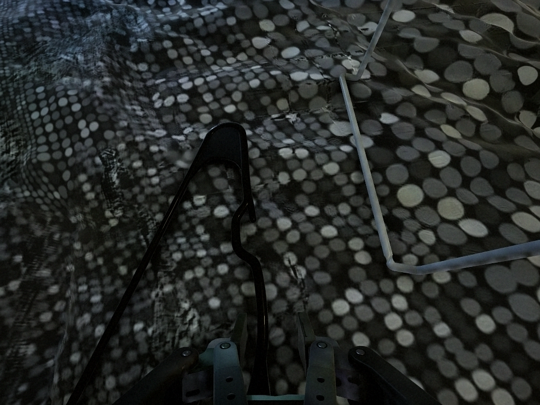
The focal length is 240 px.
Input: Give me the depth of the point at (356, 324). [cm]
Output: 18.3 centimetres
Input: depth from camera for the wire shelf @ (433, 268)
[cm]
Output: 16.0 centimetres
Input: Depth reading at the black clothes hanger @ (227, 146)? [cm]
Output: 23.2 centimetres
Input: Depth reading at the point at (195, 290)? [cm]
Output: 19.4 centimetres
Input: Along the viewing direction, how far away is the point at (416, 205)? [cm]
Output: 22.2 centimetres
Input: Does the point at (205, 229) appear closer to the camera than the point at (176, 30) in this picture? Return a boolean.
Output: true
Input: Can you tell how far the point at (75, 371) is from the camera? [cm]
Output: 18.3 centimetres
